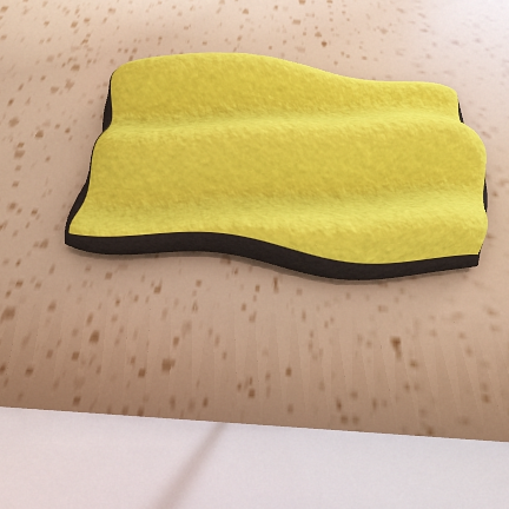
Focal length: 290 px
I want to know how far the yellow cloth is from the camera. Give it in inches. About 6.9 in
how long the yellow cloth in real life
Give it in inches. About 9.6 in
